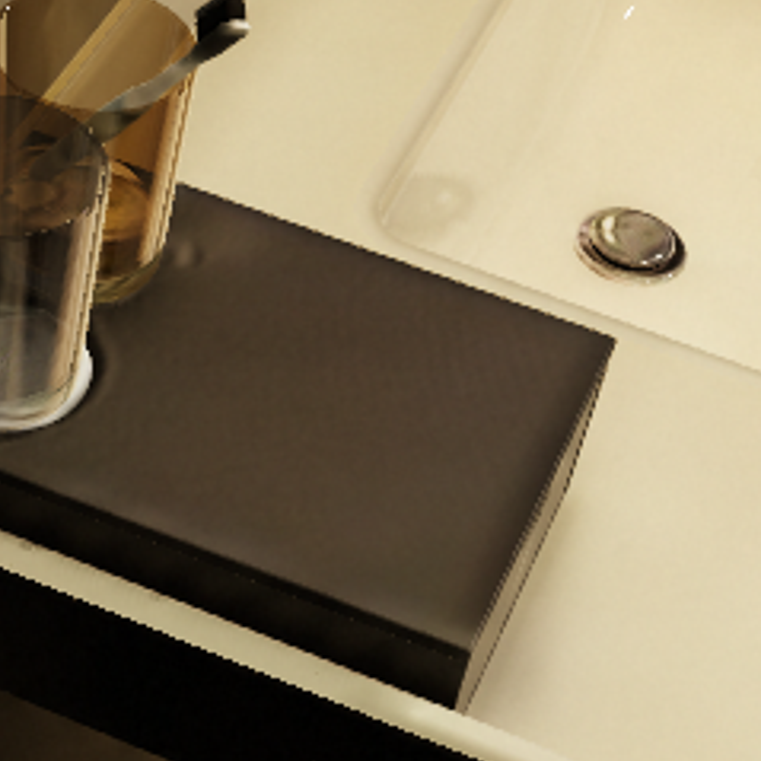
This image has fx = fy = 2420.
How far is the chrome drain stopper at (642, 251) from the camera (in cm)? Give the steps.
Actual size ~ 6.4 cm
Endpoints: (576, 229), (684, 265)
Size in pixels = sqrt((684 - 576)**2 + (265 - 229)**2) = 114 px
Distance = focal length * actual size / size in pixels = 2420 * 6.4 / 114 = 135.9 cm
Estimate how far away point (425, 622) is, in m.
0.83
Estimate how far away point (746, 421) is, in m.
1.04
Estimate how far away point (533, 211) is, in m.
1.36
